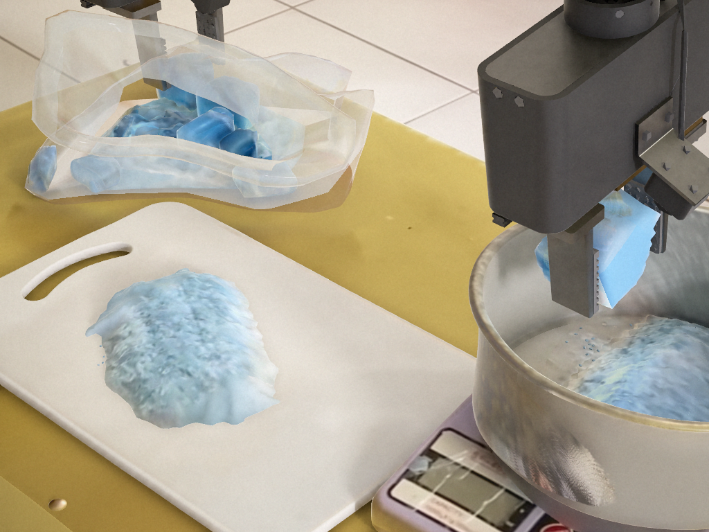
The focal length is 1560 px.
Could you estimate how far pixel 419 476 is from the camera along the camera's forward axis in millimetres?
800

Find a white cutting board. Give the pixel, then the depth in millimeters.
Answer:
(258, 480), 818 millimeters

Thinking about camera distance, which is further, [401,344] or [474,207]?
[474,207]

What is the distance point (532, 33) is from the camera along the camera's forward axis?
2.269 ft

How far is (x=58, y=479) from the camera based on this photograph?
2.723ft

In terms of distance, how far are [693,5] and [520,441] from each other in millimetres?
221

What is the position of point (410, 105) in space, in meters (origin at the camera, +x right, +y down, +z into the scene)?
(0.061, -0.174, 1.702)

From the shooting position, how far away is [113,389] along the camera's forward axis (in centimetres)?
88.1

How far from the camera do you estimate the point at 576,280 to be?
0.758 m

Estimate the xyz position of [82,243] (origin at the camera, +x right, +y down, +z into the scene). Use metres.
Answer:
(-0.176, -0.014, 1.008)

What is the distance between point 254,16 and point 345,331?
102.9 centimetres

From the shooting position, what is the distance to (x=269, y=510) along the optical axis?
2.620 feet

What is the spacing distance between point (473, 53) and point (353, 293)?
0.898 meters

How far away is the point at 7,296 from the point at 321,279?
0.633 feet

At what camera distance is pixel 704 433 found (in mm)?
703

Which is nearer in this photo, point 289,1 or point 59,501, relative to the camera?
point 59,501

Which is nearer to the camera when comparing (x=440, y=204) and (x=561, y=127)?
(x=561, y=127)

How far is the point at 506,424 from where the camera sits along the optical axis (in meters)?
0.764
